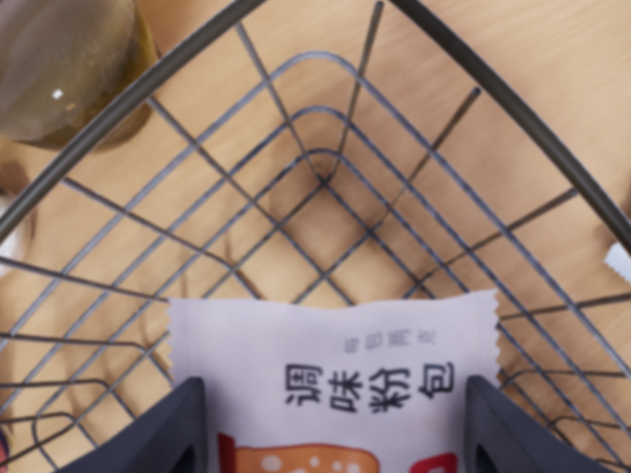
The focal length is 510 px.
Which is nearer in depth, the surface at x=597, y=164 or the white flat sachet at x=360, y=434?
white flat sachet at x=360, y=434
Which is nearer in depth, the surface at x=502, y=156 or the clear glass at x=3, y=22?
clear glass at x=3, y=22
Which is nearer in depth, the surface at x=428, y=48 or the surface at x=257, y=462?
surface at x=257, y=462
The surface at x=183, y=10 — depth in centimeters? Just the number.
23.4
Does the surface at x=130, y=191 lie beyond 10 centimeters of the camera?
yes
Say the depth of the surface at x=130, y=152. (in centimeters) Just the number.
22.7
